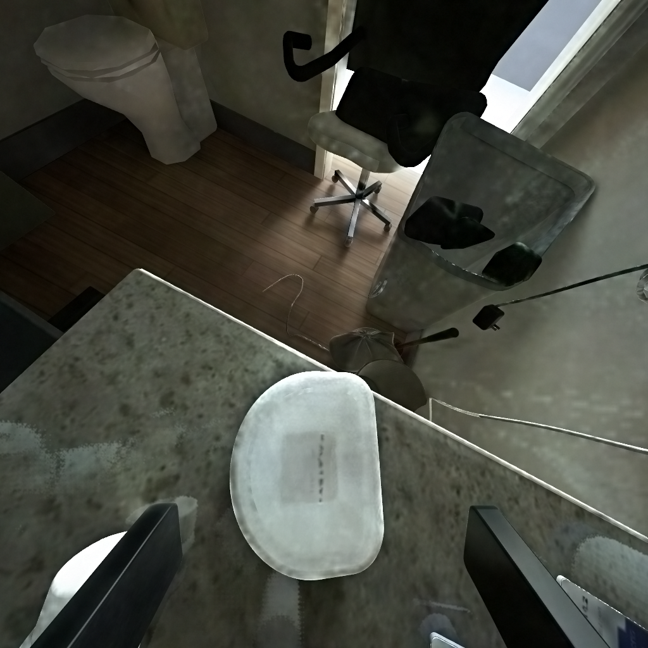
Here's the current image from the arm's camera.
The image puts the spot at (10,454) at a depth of 93 millimeters.
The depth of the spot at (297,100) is 1127 millimeters.
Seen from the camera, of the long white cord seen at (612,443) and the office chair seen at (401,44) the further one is the office chair.
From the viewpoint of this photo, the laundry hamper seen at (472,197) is 688 millimeters away.
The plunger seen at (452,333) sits 635 millimeters from the camera.
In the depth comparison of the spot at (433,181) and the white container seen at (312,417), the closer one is the white container seen at (312,417).
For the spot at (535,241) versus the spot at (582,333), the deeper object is the spot at (535,241).
